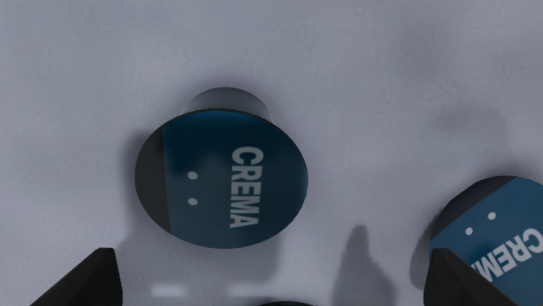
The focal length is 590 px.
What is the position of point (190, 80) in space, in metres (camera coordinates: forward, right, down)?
(0.146, -0.020, -0.018)

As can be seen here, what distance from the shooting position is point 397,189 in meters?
0.166

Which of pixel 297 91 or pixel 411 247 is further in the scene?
pixel 411 247

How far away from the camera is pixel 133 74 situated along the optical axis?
14.5 centimetres

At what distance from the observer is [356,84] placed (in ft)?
0.483

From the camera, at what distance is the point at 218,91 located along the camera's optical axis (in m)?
0.142

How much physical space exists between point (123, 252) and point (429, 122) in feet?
0.320

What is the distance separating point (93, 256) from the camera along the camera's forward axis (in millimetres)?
106

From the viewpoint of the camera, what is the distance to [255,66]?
0.144 m

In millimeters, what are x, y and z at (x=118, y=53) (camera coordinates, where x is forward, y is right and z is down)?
(142, -37, -24)

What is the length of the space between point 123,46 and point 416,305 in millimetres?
124

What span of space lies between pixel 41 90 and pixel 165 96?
0.031m

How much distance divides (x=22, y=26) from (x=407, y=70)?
9.3 cm

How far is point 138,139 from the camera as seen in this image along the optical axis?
0.156 m

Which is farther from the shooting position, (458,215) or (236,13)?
(458,215)

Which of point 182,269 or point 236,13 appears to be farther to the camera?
point 182,269

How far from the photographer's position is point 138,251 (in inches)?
7.03
